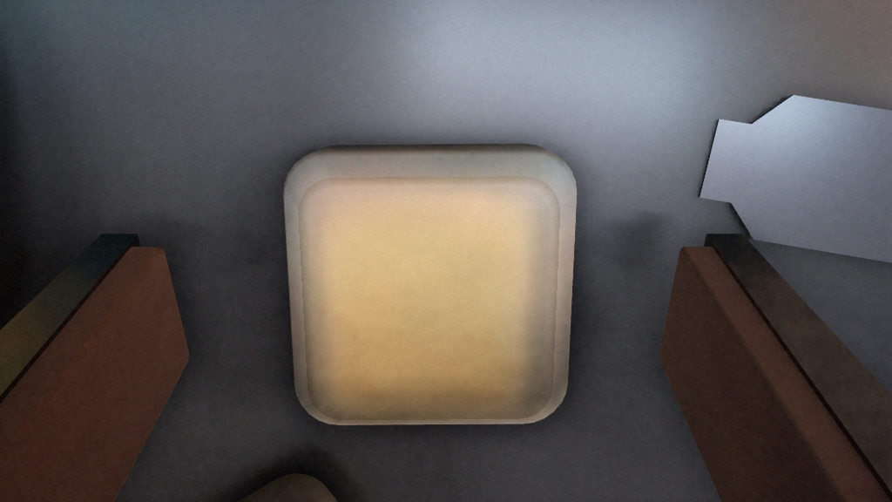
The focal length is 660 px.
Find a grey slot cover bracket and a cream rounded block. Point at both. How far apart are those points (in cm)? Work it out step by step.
Grey slot cover bracket: pixel (780, 166), depth ≈ 8.3 cm
Cream rounded block: pixel (479, 234), depth ≈ 7.3 cm
Offset across the image ≈ 3.9 cm
Depth offset = 8.3 − 7.3 = 1.0 cm
Total distance = √(offset across the image² + depth offset²) = √(3.9² + 1.0²) = 4.0 cm
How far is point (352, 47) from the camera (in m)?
0.081
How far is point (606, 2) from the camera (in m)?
0.080
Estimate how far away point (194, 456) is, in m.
0.095
